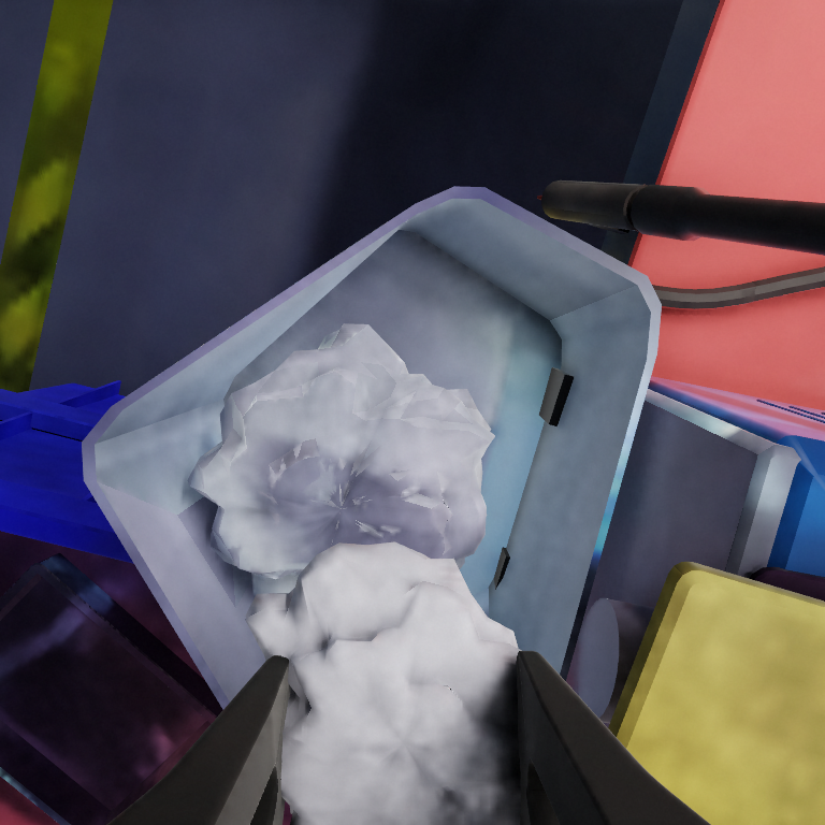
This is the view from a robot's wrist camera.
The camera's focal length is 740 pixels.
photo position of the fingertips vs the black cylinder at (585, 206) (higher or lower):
lower
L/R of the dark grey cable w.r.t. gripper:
right
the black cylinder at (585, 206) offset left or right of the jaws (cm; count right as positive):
5.2
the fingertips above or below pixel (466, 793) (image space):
above
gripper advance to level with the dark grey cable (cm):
12.1
